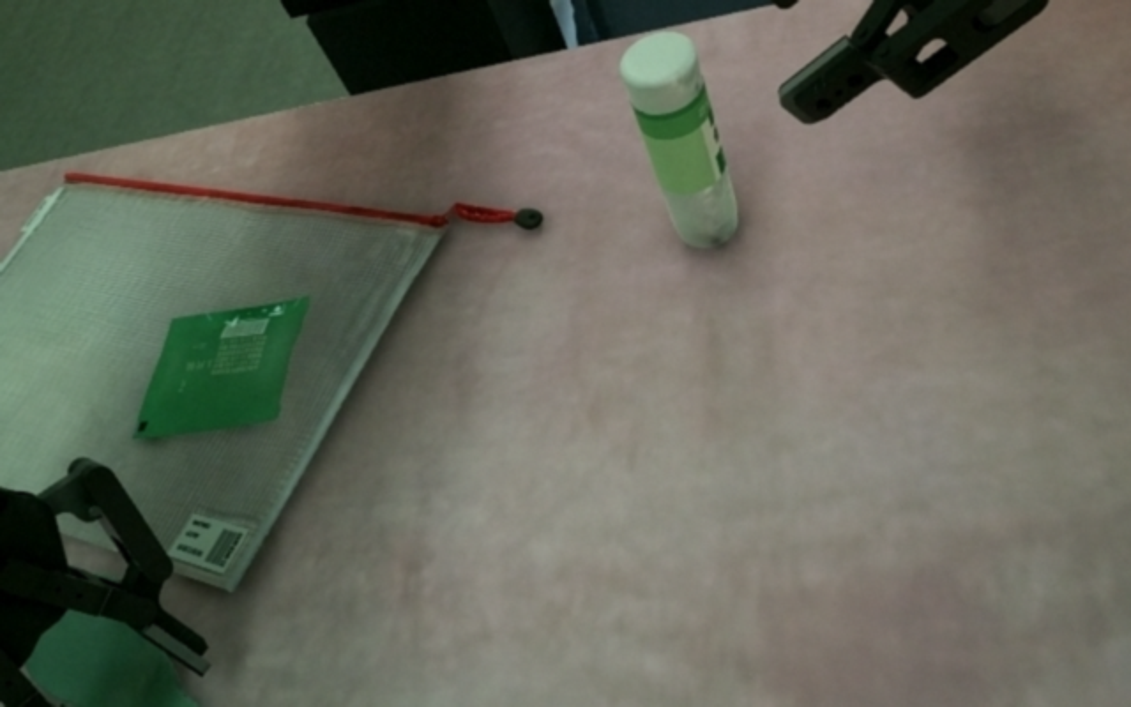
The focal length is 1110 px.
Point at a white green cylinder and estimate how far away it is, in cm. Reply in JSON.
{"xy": [700, 191], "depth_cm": 53.7}
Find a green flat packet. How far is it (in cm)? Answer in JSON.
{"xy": [239, 372], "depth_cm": 61.7}
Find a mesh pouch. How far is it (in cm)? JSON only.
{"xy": [197, 488], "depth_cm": 58.6}
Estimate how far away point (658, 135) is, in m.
0.510
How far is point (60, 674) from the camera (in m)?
0.540
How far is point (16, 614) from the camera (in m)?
0.438
